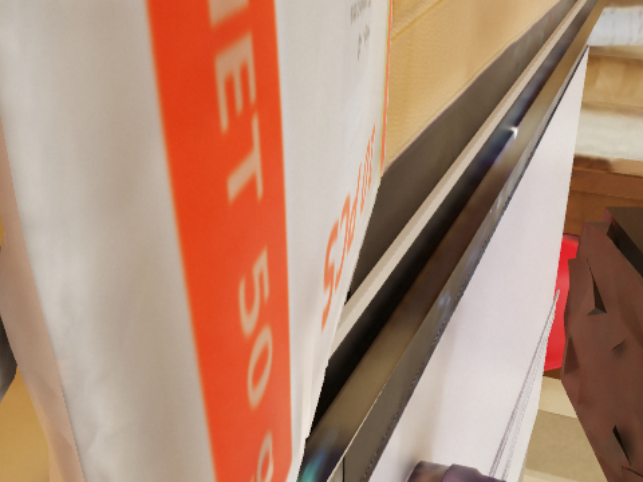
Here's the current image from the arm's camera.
Compute the depth of the large white board at (x=516, y=307) in camera coordinates. (in mm)
745 mm
Is the separation between pixel (x=122, y=189) and the camera under 91 mm?
Yep
What is the distance between the camera and the long straightedge ruler at (x=336, y=421) in mm?
253 mm
